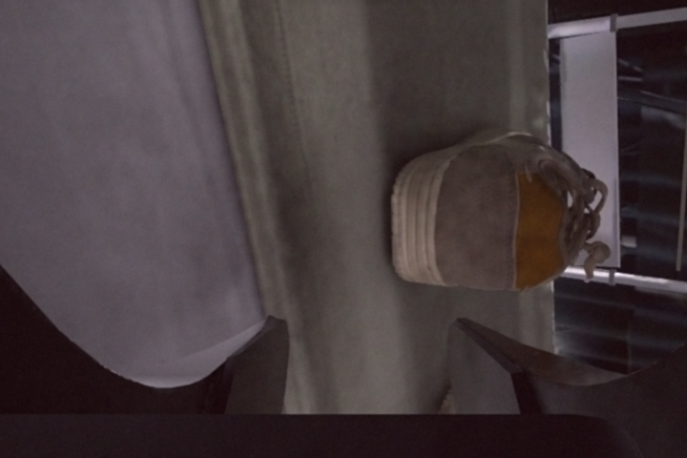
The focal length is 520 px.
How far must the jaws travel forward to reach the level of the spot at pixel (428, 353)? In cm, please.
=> Roughly 7.0 cm.
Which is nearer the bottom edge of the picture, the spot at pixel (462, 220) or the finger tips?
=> The finger tips are closer to the bottom edge than the spot at pixel (462, 220).
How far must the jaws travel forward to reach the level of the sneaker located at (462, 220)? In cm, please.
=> Roughly 6.2 cm.
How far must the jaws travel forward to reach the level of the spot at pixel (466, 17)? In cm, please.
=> Roughly 18.5 cm.
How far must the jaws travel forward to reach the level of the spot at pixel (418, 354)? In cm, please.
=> Roughly 6.5 cm.
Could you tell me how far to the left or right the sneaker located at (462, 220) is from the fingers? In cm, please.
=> 3.8 cm to the right, approximately.
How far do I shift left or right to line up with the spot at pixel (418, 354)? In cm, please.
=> About 2.8 cm to the right.
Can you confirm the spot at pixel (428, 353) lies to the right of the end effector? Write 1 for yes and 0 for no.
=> 1
